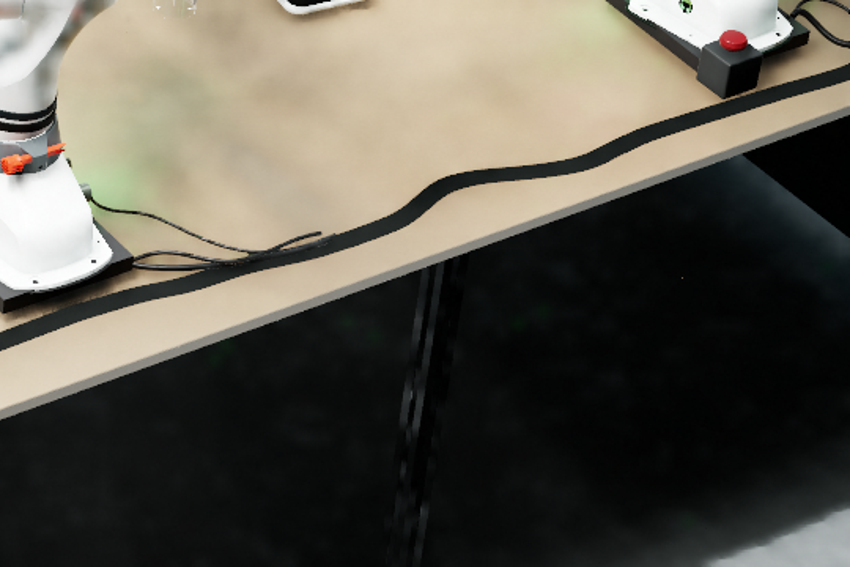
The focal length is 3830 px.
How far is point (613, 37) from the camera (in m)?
4.948
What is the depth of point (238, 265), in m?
4.454
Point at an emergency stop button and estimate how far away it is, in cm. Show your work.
Position in the image: (734, 71)
Edge pixels: (722, 99), (736, 29)
Size in the image = sqrt((736 - 722)^2 + (99 - 29)^2) = 71 px
Real size ≈ 8.9 cm
Depth = focal length * real size / size in the image = 3830 * 8.9 / 71 = 480.1 cm
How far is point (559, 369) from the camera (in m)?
5.611
